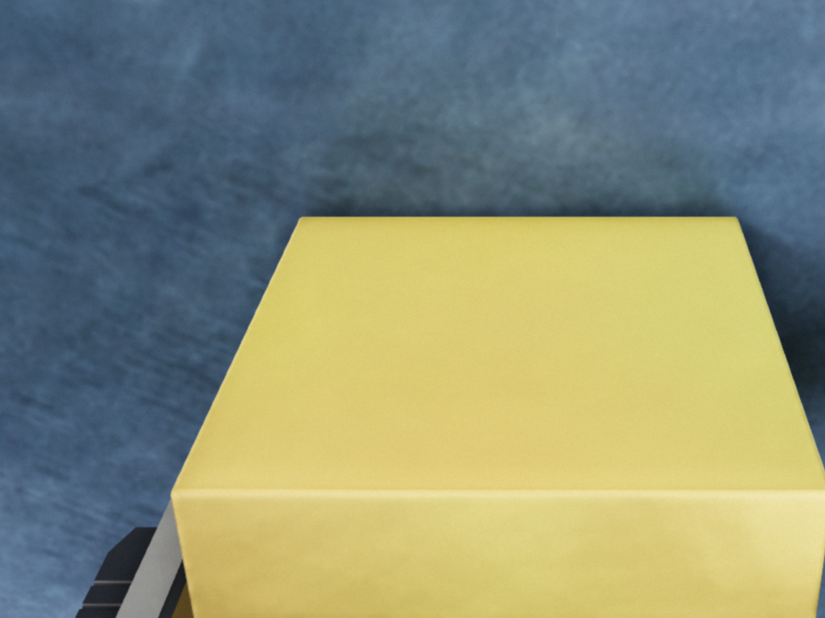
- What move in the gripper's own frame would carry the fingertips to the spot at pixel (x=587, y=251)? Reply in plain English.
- About 0.3 inches right, 1.3 inches up and 0.7 inches forward.
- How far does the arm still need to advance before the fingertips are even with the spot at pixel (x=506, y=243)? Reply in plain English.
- The spot at pixel (x=506, y=243) is 0.8 inches ahead.
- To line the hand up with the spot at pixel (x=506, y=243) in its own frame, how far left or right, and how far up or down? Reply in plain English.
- To center the spot at pixel (x=506, y=243) on the tool axis, the gripper moves 0.2 inches left and 1.3 inches up.
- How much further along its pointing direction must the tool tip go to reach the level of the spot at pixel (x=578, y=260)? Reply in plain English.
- That'd be 0.6 inches.
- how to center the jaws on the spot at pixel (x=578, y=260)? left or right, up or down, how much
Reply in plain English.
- It needs 0.2 inches right and 1.3 inches up.
